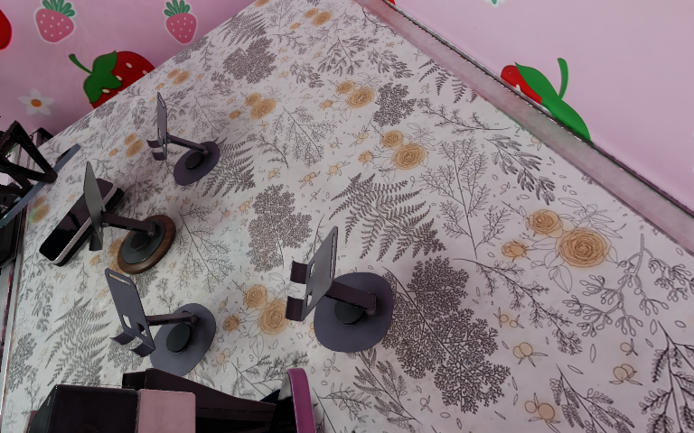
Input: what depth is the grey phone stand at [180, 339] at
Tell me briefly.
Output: Its depth is about 49.8 centimetres.
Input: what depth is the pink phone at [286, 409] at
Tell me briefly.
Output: Its depth is about 20.4 centimetres.
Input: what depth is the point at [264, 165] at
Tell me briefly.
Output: Its depth is about 62.8 centimetres.
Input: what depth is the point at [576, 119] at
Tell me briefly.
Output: Its depth is about 47.1 centimetres.
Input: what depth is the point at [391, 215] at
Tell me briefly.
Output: Its depth is about 49.1 centimetres.
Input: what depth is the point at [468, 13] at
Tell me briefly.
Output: Its depth is about 55.3 centimetres.
